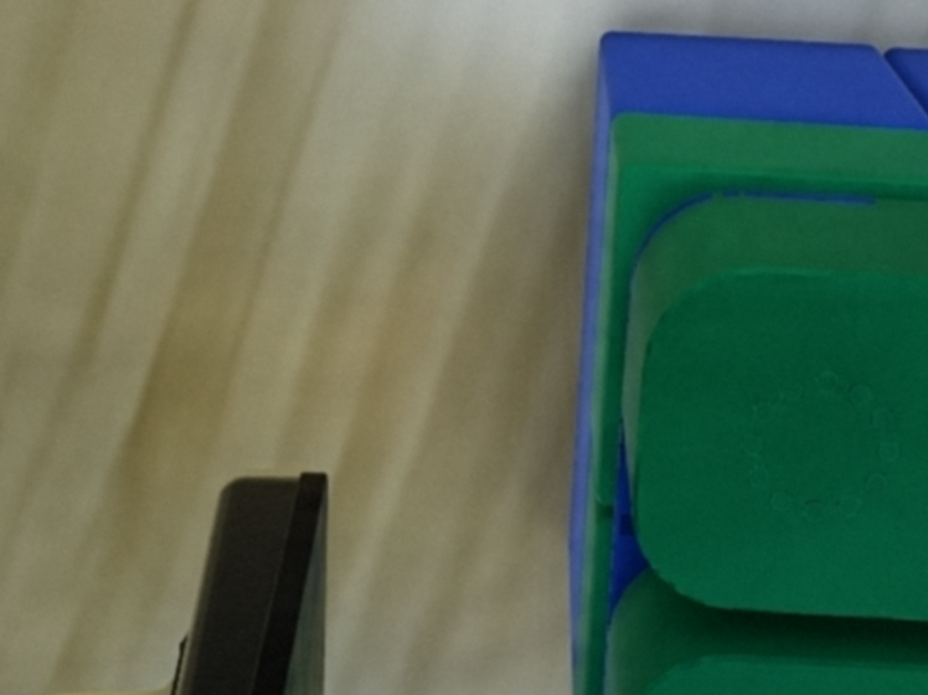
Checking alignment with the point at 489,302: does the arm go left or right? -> left
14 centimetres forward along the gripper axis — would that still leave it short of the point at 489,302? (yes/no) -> no
